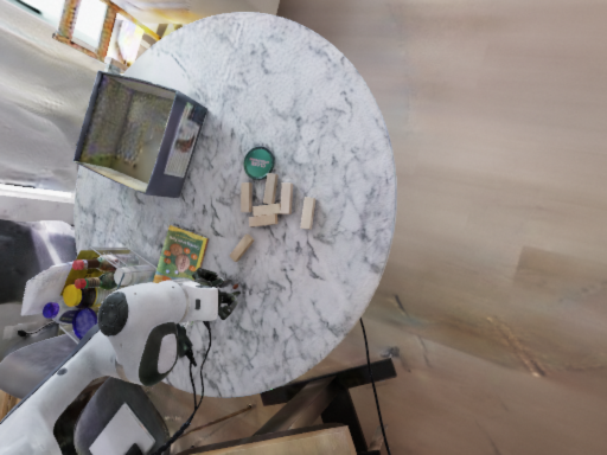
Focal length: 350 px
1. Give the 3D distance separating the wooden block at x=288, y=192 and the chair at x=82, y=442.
1.492 meters
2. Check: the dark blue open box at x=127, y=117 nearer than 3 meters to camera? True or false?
True
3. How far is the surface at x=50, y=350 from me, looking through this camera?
1.387 meters
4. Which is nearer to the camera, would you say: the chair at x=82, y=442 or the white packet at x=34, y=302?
The white packet
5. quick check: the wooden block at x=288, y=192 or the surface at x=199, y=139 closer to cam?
The wooden block at x=288, y=192
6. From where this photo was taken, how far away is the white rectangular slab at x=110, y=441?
1.424 meters
